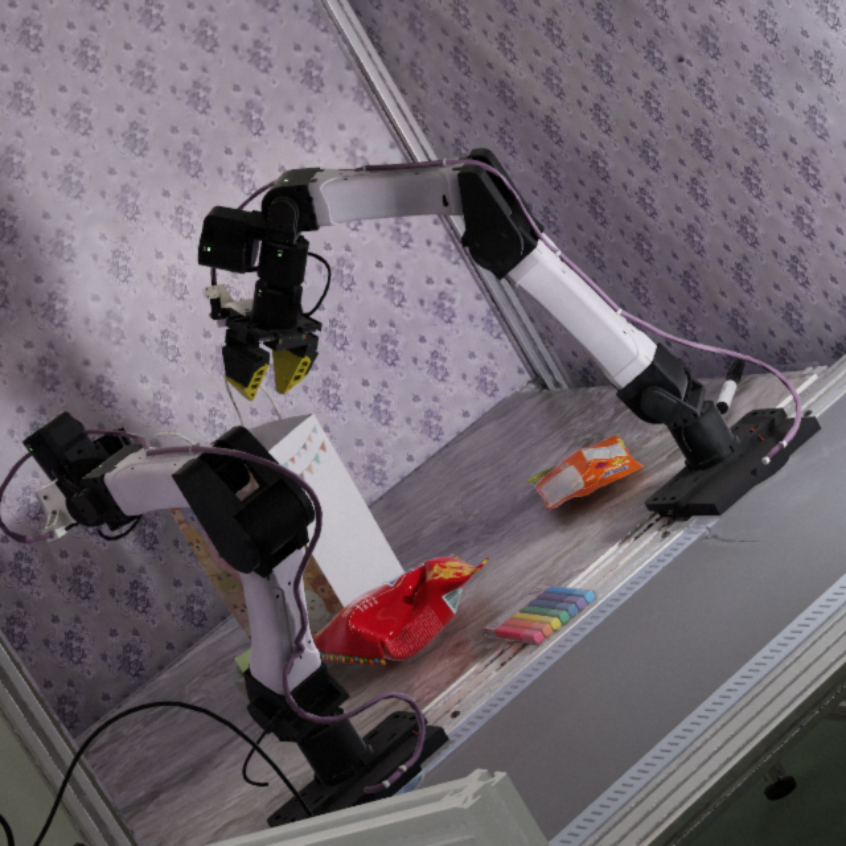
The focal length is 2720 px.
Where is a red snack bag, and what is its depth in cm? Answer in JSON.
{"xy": [398, 608], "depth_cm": 321.2}
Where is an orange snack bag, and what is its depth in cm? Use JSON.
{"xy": [588, 461], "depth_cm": 343.7}
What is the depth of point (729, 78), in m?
3.348
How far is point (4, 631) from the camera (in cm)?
360.6
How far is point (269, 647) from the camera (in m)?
2.875
